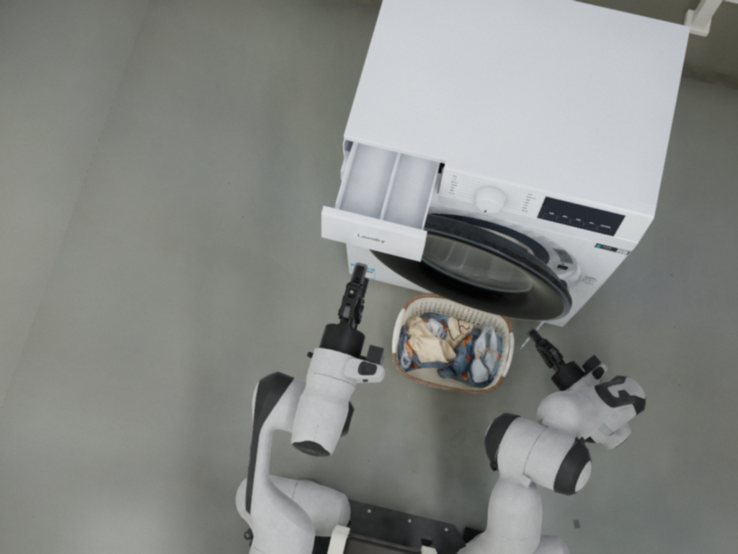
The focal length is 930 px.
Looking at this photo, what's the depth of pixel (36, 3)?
approximately 2.79 m
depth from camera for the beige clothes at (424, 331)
approximately 2.42 m
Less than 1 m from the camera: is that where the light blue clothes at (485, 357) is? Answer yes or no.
no
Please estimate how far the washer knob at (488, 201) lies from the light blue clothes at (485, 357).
approximately 0.78 m
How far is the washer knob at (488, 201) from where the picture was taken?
approximately 1.74 m
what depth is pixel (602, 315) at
approximately 2.53 m
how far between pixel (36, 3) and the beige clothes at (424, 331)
approximately 1.54 m
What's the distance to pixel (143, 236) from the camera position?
approximately 2.59 m
